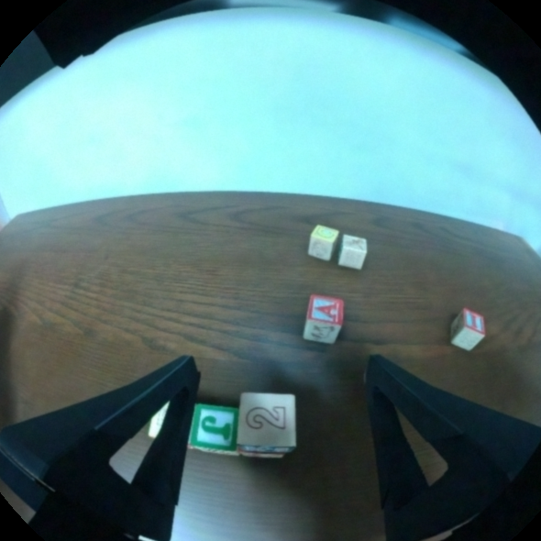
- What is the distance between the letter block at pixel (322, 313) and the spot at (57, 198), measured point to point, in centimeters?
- 83.6 cm
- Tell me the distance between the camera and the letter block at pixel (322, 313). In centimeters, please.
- 20.1 cm
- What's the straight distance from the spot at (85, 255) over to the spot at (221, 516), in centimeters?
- 38.1 cm
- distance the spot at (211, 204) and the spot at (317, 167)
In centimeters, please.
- 24.0 cm
